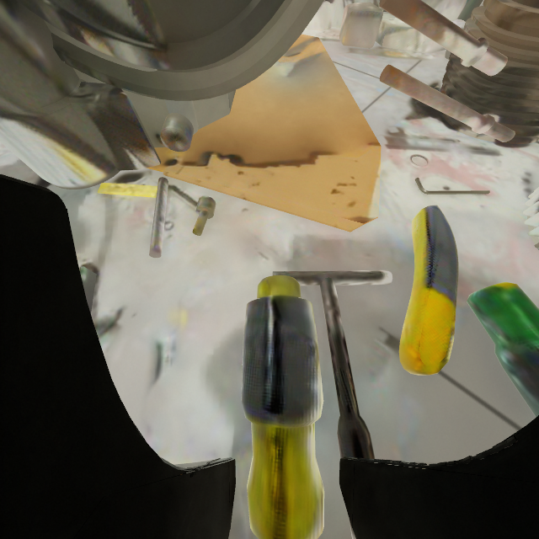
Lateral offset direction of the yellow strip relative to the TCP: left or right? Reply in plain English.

Easy: left.

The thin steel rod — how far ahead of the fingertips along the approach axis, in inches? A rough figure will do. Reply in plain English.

3 inches forward.

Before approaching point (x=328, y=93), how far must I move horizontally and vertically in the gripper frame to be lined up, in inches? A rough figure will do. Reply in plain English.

You'd move 2 inches right and 11 inches up.

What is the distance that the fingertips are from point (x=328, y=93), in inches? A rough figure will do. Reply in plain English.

The gap is 13 inches.

